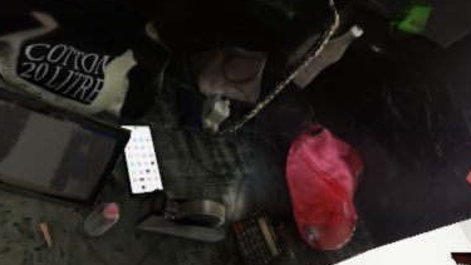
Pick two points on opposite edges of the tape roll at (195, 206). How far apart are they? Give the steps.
Physical size ≈ 9.4 cm
Opposite edges: (178, 206), (224, 215)
Size in pixels = √((224 − 178)² + (215 − 206)²) = 47 px
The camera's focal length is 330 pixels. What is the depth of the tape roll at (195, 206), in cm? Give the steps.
Depth = focal length × physical size / size in pixels = 330 × 9.4 / 47 = 66.0 cm
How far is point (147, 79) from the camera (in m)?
0.73
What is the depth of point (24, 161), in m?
0.56
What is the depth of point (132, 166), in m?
0.72
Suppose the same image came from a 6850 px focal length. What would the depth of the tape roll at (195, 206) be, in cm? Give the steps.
Depth = focal length × physical size / size in pixels = 6850 × 9.4 / 47 = 1370.0 cm
